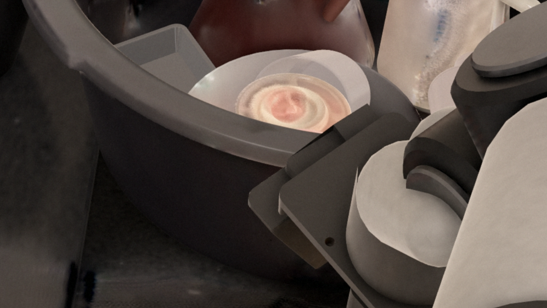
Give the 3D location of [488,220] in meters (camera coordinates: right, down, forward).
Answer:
(0.047, 0.015, 0.312)

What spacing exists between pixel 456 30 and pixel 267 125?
0.23 m

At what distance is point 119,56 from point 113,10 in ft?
0.70

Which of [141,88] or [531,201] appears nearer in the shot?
[531,201]

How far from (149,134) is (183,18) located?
0.23 meters

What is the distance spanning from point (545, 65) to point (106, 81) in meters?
0.39

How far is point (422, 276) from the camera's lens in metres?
0.53

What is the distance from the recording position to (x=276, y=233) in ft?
1.97

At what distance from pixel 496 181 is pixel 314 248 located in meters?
0.31

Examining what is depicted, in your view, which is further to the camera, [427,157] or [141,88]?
[141,88]

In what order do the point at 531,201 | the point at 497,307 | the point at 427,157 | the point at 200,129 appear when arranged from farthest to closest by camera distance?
the point at 200,129 > the point at 427,157 > the point at 531,201 > the point at 497,307

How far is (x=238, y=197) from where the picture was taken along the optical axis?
2.550 ft

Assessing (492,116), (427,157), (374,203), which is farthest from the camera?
(374,203)

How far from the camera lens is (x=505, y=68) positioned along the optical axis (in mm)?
387

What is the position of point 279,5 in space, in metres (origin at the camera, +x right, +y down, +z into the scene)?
(0.004, -0.095, 0.902)

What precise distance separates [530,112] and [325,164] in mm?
219

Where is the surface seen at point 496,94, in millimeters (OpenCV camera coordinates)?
(60, -16, 385)

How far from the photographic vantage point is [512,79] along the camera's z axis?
387 millimetres

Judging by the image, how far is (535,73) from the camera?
1.254 ft

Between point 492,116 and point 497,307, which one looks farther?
point 492,116

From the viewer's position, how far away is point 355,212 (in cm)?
52.8

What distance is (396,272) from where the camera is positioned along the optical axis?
52.9cm

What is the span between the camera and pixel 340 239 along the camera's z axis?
1.841 feet
